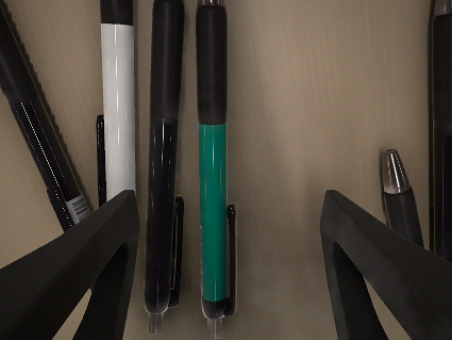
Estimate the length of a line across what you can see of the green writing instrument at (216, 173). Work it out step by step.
True size ~ 12.8 cm
Opposite edges: (213, 5), (220, 336)
Apparent size = sqrt((220 - 213)**2 + (336 - 5)**2) = 331 px
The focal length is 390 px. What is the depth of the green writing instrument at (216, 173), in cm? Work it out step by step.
Depth = focal length * true size / apparent size = 390 * 12.8 / 331 = 15.1 cm
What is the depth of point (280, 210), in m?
0.158
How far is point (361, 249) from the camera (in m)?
0.084
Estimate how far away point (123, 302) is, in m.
0.102
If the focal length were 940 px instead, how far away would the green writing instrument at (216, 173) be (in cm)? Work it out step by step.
Depth = focal length * true size / apparent size = 940 * 12.8 / 331 = 36.4 cm
